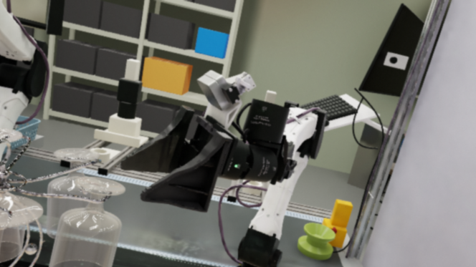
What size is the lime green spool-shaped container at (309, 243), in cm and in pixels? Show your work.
Actual span ≈ 9.3 cm
Edge pixels: (301, 236), (331, 246)
Apparent span = √((331 - 301)² + (246 - 236)²) = 32 px
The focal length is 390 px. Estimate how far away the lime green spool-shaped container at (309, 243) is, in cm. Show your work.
Distance from the camera = focal length · actual span / apparent span = 390 · 9.3 / 32 = 113.3 cm
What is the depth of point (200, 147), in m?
0.53
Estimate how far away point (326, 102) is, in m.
1.12
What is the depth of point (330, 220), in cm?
118.7
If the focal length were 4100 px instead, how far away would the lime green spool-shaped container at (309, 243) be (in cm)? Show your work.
Distance from the camera = focal length · actual span / apparent span = 4100 · 9.3 / 32 = 1191.6 cm
